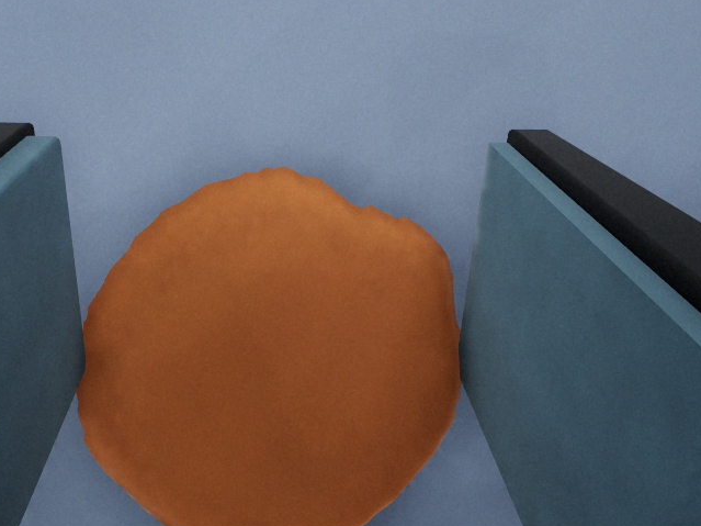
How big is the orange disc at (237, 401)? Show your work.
Physical size ≈ 4.3 cm
Edges: (147, 512), (391, 216)
Apparent size = √((391 - 147)² + (512 - 216)²) = 384 px
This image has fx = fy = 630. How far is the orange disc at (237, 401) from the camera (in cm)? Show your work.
Distance = focal length × physical size / apparent size = 630 × 4.3 / 384 = 7.1 cm
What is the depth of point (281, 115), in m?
0.115
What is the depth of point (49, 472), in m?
0.106
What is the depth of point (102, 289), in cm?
7.6
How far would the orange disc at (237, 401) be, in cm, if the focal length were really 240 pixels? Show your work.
Distance = focal length × physical size / apparent size = 240 × 4.3 / 384 = 2.7 cm
